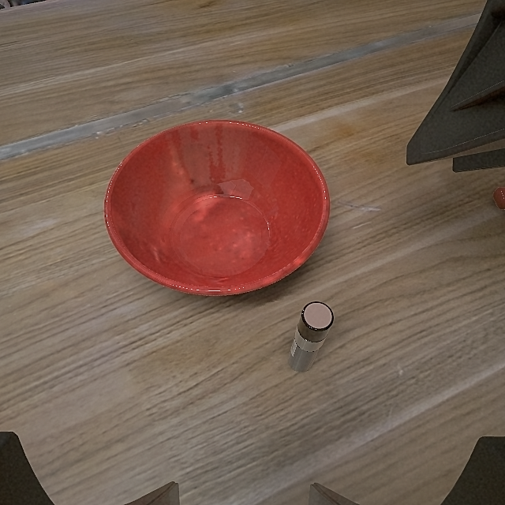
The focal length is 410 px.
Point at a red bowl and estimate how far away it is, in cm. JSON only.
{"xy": [224, 196], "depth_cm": 36.2}
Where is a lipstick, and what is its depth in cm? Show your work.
Location: (322, 314)
Opposite edges: (306, 339), (324, 303)
Size in the image = √((324 − 306)² + (339 − 303)²) = 40 px
Real size ≈ 2.3 cm
Distance = focal length × real size ÷ size in the image = 410 × 2.3 ÷ 40 = 23.6 cm
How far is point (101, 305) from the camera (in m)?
0.31
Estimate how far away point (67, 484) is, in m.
0.24
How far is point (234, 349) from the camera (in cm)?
29.1
